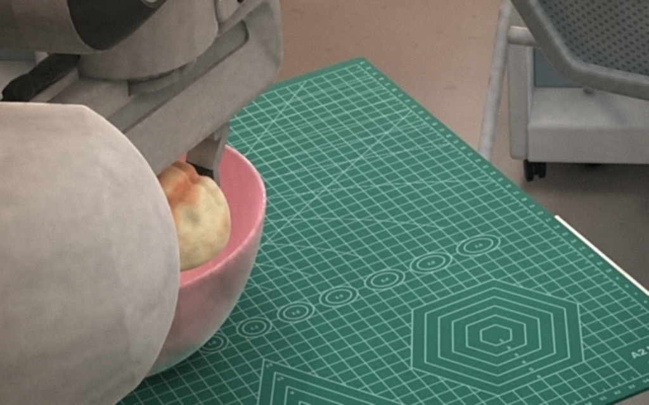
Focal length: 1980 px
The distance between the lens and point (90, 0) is 0.8 m.
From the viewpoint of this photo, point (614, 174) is 2.8 m away.
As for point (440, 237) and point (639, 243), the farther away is point (639, 243).
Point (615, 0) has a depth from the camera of 2.1 m.
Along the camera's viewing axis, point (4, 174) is 0.6 m out.
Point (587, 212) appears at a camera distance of 2.7 m.
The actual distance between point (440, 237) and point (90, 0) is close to 0.5 m.
